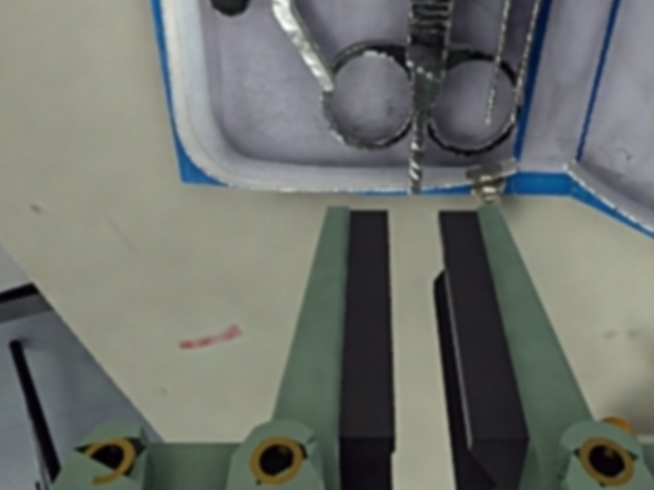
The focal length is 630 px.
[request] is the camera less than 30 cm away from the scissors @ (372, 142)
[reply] Yes
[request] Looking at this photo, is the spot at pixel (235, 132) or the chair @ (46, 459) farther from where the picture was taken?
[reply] The chair @ (46, 459)
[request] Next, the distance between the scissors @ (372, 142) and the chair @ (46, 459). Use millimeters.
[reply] 1184 mm
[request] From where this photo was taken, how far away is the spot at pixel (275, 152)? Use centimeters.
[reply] 15.5 cm
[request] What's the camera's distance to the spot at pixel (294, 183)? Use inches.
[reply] 6.0 in
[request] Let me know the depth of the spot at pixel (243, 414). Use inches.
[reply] 8.8 in
